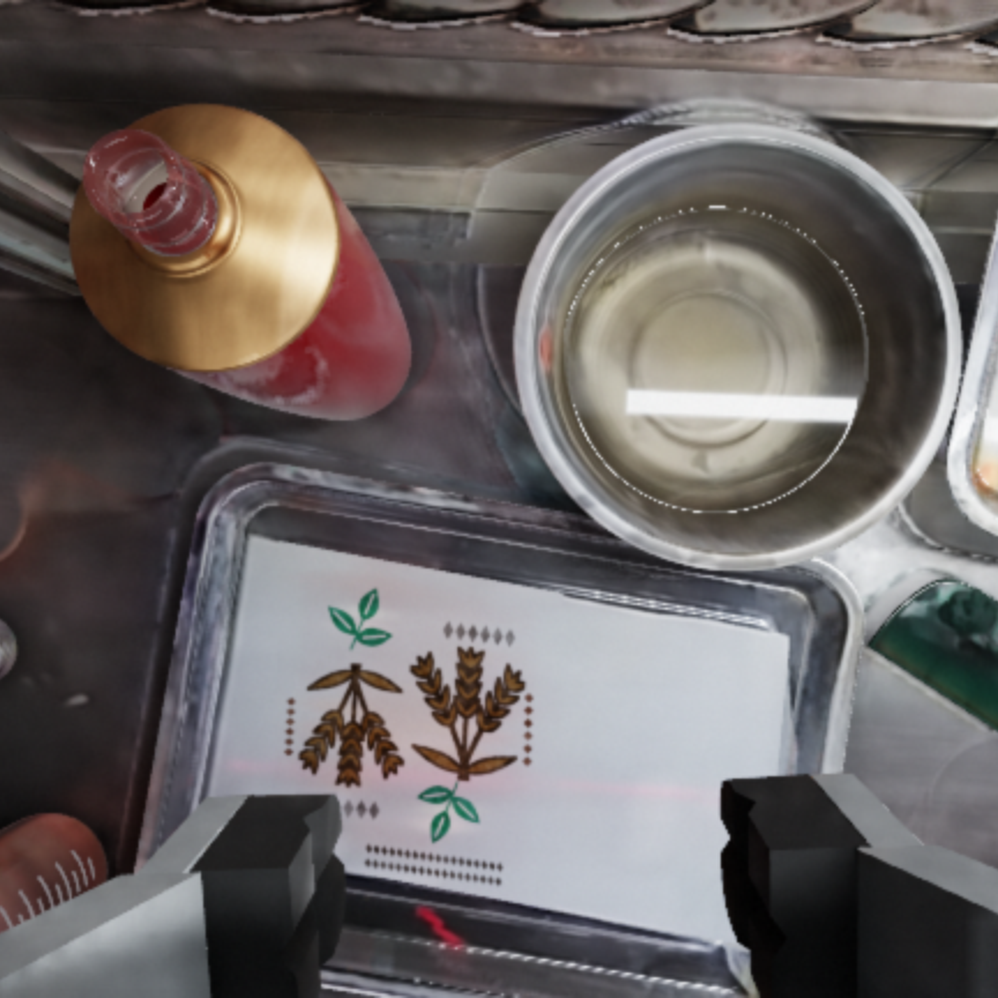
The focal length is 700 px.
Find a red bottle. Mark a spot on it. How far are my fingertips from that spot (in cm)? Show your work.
Where the fingertips would meet: at (531, 835), depth ≈ 8.5 cm
Red bottle: at (179, 257), depth ≈ 18.5 cm
Forward = object depth − fingertip depth = 18.5 − 8.5 = 10.0 cm
Right of the fingertips ≈ -9.4 cm
Down from the fingertips ≈ -10.5 cm
Distance = √(forward² + right² + down²) = √(10.0² + (-9.4)² + (-10.5)²) = 17.3 cm
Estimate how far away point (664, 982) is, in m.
0.369
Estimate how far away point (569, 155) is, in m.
0.370
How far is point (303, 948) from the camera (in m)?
0.070
